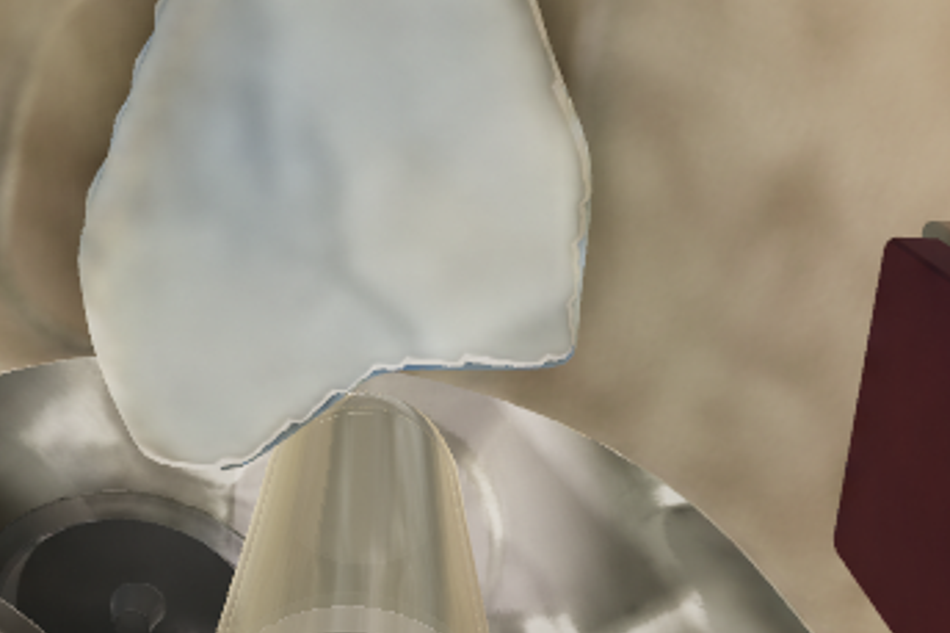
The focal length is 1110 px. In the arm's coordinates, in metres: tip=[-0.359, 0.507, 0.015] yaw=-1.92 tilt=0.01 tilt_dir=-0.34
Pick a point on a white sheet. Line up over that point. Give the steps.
White sheet: pixel (374, 145)
Where the gripper would land: (355, 205)
Offset right in the image ~ 0.002 m
Offset up in the image ~ 0.006 m
Image right, in the arm's axes = (cos(yaw), sin(yaw)) = (cos(-1.92), sin(-1.92)) = (-0.342, -0.940)
Image up, in the arm's axes = (-sin(yaw), cos(yaw)) = (0.940, -0.342)
Move = offset right * image right + offset up * image up = 0.002 * (-0.342, -0.940) + 0.006 * (0.940, -0.342) = (0.005, -0.004) m
Goal = tip + move = (-0.359, 0.507) + (0.005, -0.004) = (-0.354, 0.503) m
Length of the move = sqrt(0.005**2 + (-0.004)**2) = 0.006 m
Lined up already (within 0.02 m)? 0.006 < 0.02, so yes
